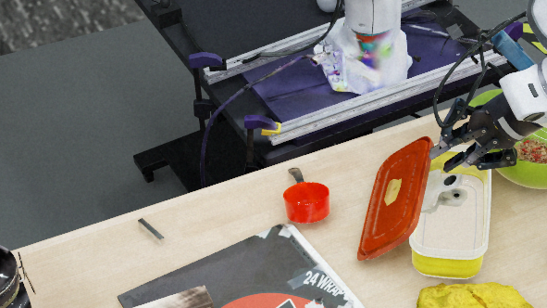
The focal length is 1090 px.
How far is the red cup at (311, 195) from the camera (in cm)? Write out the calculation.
Actual size ≈ 7.6 cm
Endpoints: (283, 195), (329, 195)
Apparent size = 329 - 283 = 46 px
Depth = focal length * actual size / apparent size = 1090 * 7.6 / 46 = 180.1 cm
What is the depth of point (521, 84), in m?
1.47
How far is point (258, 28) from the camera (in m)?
2.46
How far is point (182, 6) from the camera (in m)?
2.54
